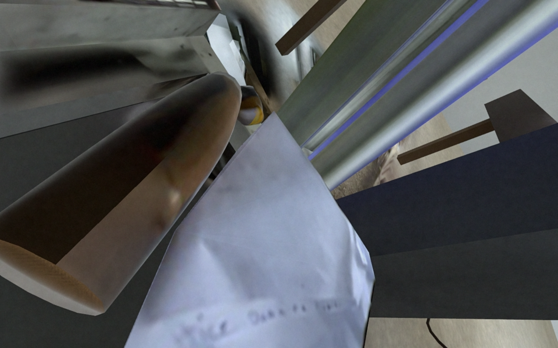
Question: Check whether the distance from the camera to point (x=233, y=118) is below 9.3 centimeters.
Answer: No.

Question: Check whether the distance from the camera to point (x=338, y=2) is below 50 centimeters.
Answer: No.

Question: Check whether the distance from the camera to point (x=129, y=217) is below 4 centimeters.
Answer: No.

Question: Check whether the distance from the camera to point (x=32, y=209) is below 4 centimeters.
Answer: No.

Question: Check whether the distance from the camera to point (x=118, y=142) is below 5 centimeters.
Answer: No.

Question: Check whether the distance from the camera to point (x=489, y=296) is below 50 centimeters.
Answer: Yes.

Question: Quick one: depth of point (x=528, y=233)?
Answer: The distance from the camera to point (x=528, y=233) is 20.8 centimeters.

